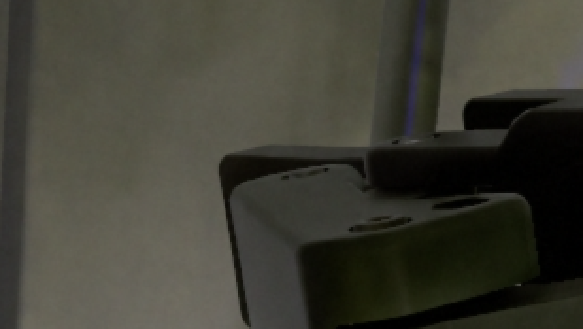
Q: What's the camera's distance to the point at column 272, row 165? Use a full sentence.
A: From the lens, the point at column 272, row 165 is about 0.435 m away.
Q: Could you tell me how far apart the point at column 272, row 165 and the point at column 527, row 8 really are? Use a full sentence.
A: From the point at column 272, row 165 to the point at column 527, row 8 it is 0.075 m.
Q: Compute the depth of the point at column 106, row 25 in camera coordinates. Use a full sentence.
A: Measured from the camera, the point at column 106, row 25 is 0.455 m away.
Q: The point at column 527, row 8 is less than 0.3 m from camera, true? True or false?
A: false
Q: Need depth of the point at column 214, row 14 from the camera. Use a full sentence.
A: The point at column 214, row 14 is at a depth of 0.465 m.
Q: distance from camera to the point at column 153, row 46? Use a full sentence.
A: From the viewpoint of this photo, the point at column 153, row 46 is 0.461 m away.
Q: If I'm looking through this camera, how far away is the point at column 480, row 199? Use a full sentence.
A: The point at column 480, row 199 has a depth from the camera of 0.353 m.
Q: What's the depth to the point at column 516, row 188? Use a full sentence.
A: The z-distance from the camera to the point at column 516, row 188 is 0.389 m.
